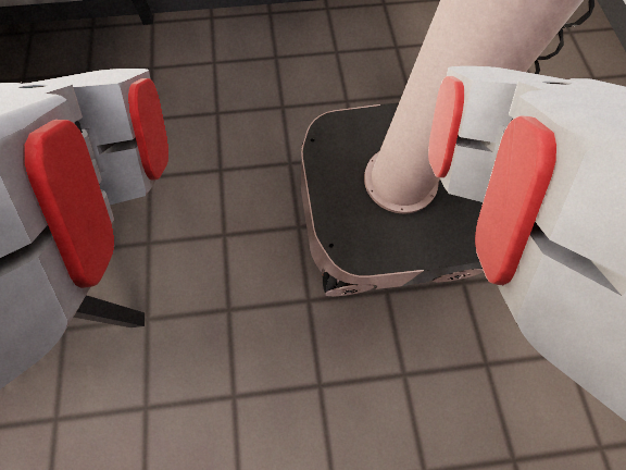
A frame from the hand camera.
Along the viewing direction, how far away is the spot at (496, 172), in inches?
Approx. 3.0in.
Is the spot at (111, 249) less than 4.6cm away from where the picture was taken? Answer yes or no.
No.
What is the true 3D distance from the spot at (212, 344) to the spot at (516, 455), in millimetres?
Approx. 886mm.
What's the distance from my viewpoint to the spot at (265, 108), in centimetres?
Approx. 130.3cm.
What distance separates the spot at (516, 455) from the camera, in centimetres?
Approx. 96.3cm.
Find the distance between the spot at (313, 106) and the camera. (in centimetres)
Approx. 131.5cm.
